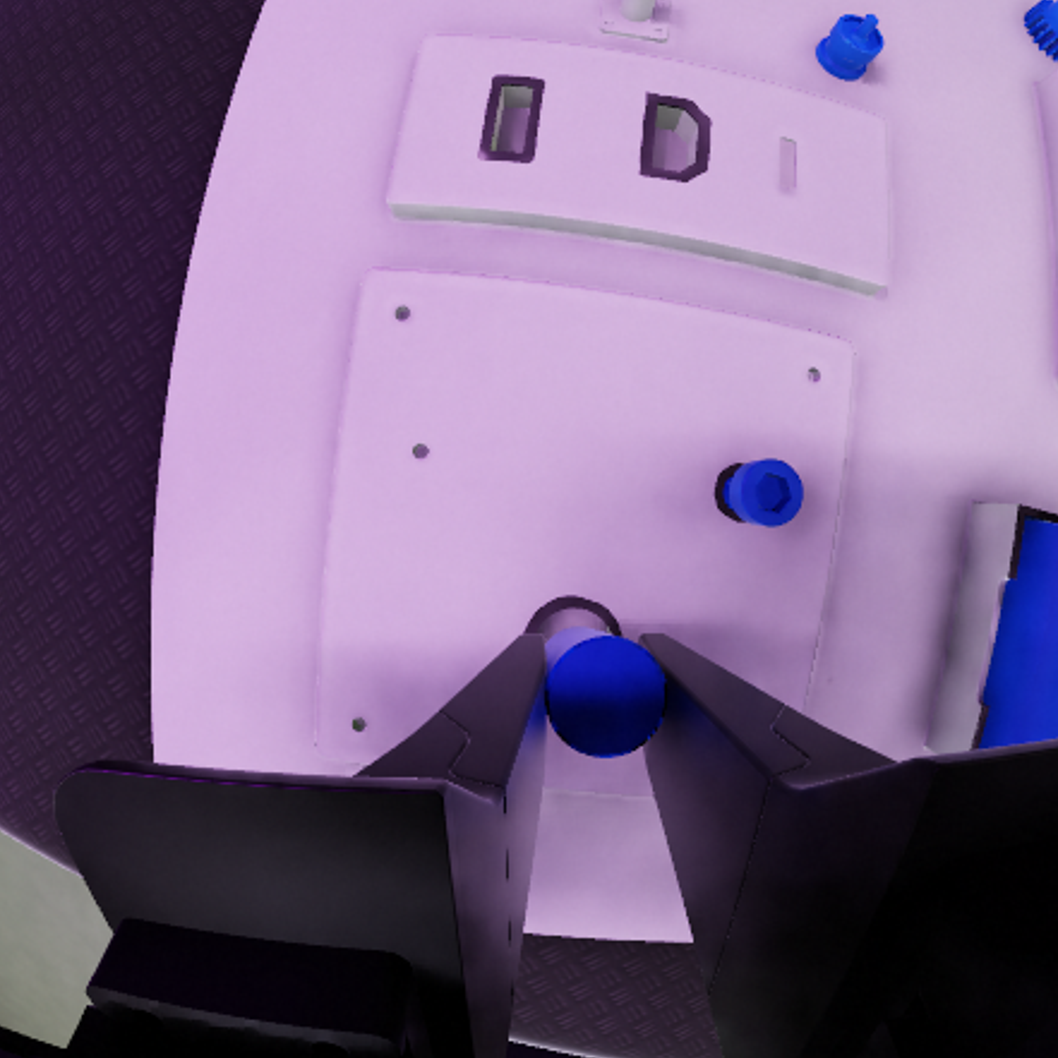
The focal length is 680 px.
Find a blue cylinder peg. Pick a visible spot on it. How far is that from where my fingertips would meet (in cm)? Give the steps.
Where the fingertips would meet: pixel (581, 664), depth ≈ 11.2 cm
Blue cylinder peg: pixel (593, 670), depth ≈ 8.7 cm
Ahead = object depth - fingertip depth = 8.7 - 11.2 = -2.5 cm
Right of the fingertips ≈ 0.0 cm
Down from the fingertips ≈ -0.2 cm
Total distance = sqrt(ahead^2 + right^2 + down^2) = sqrt((-2.5)^2 + 0.0^2 + (-0.2)^2) = 2.5 cm
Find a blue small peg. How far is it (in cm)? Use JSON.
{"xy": [761, 495], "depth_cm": 12.7}
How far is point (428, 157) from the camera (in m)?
0.13
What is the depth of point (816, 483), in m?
0.14
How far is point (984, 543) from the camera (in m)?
0.14
